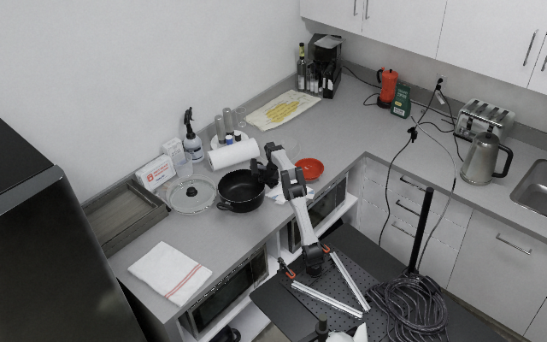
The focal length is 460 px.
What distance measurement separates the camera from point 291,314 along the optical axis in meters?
1.815

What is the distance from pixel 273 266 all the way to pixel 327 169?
0.626m

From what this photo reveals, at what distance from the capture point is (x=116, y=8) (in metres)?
2.008

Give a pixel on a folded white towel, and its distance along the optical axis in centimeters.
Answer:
(169, 274), 206.8 centimeters

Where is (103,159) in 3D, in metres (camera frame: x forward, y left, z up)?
(2.302, 0.852, 0.058)

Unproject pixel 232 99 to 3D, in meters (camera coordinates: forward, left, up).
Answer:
(2.816, 0.255, 0.438)

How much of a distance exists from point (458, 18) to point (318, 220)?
129.5 cm

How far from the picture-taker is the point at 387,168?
263.9 cm

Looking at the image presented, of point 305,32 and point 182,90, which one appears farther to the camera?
point 305,32

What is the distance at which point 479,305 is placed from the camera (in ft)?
8.877

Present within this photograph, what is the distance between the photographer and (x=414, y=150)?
103.66 inches

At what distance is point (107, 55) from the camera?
2071 millimetres

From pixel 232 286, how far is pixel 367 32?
1614 mm

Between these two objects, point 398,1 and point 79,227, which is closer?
point 79,227

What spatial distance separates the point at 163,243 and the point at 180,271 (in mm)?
201

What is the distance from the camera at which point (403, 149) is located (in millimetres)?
2644

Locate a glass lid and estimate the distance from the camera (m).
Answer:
(199, 199), 2.304 m

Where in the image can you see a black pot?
[234, 198]

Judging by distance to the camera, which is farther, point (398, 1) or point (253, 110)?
point (253, 110)

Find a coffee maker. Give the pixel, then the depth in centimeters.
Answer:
(333, 83), 302.8 centimeters

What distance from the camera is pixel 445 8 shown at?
2.264m

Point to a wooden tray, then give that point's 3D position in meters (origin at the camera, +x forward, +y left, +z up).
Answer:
(123, 212), at (2.316, 0.758, -0.209)

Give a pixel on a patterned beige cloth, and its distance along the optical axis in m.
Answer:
[302, 103], 3.031 m
